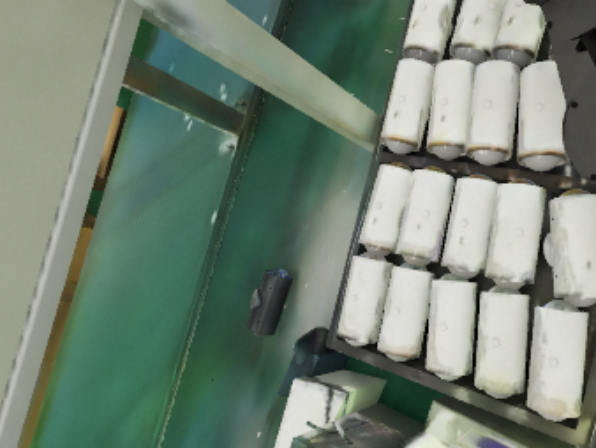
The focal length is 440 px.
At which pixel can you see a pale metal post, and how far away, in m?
[194,13], 0.391 m

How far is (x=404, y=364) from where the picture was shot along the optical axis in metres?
0.516

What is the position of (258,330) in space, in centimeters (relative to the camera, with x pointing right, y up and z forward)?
(-5.4, -17.9, 75.8)

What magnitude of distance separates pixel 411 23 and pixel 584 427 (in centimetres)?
50.8

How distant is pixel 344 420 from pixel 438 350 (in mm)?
176

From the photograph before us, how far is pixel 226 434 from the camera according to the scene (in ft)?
2.724

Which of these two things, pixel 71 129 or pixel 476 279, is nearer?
pixel 71 129

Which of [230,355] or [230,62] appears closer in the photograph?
[230,62]

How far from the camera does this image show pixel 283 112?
2.840 feet

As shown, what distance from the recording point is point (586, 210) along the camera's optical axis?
0.385 m

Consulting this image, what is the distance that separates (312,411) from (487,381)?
25.4 cm

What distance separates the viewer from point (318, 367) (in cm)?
63.2

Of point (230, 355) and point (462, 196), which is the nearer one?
point (462, 196)

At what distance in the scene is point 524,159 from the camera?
1.469ft

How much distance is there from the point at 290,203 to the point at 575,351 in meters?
0.545

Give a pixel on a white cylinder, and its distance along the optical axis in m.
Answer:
[395, 129], 0.540 m

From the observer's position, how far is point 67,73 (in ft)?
1.164

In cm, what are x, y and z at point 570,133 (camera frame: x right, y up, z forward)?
(15.0, 5.0, 21.7)

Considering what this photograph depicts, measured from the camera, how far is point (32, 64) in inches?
13.40
